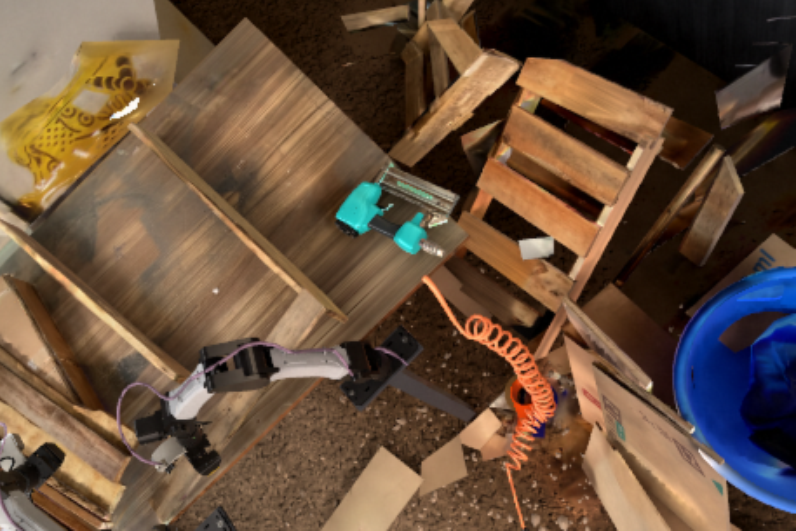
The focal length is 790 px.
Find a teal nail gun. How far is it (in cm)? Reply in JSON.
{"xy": [364, 216], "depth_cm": 191.9}
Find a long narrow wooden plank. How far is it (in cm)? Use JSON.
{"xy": [310, 310], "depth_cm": 184.2}
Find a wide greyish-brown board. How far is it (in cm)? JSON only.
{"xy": [74, 437], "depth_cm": 196.4}
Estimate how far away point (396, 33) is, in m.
3.151
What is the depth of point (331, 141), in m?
2.103
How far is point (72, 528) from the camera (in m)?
1.894
